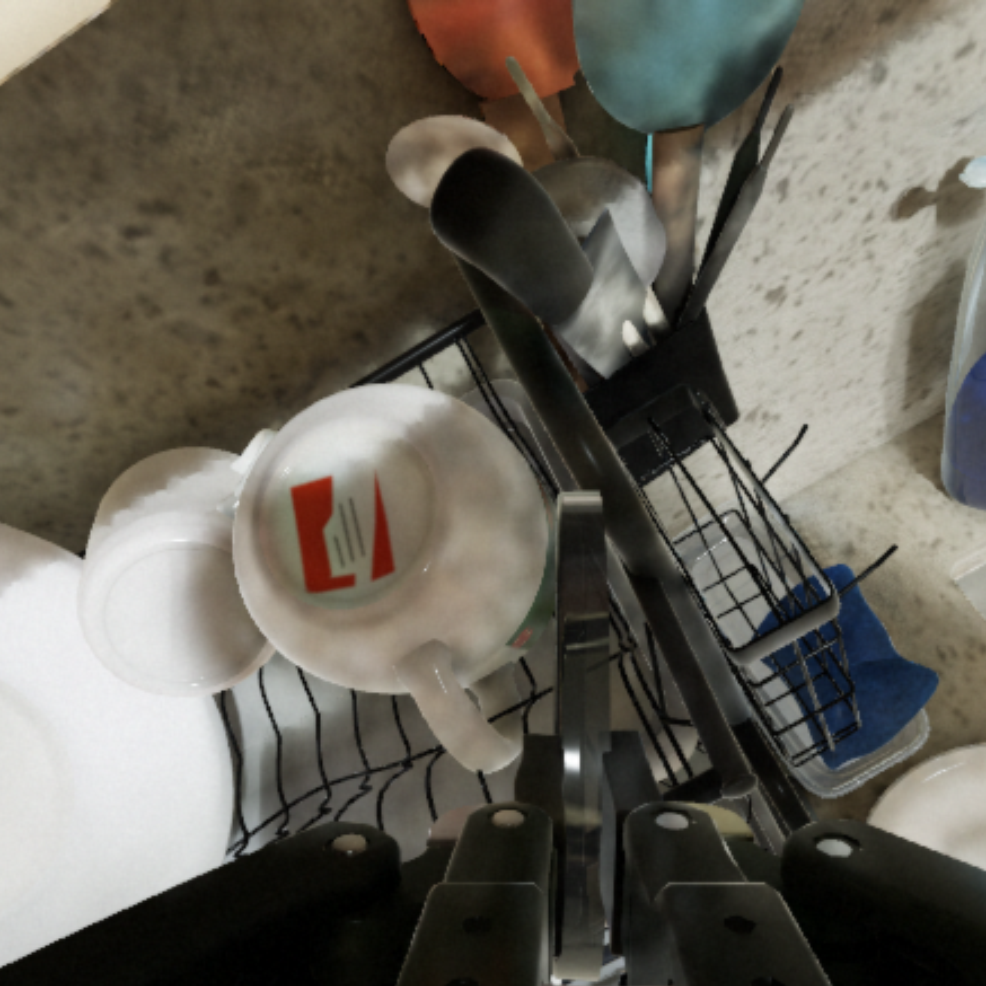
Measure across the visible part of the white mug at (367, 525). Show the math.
Real span ~ 12.4 cm
Endpoints: (257, 459), (542, 631)
Span in the image = sqrt((542 - 257)**2 + (631 - 459)**2) = 333 px
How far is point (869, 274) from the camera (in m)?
0.504
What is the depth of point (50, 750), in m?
0.361
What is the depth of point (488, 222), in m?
0.192
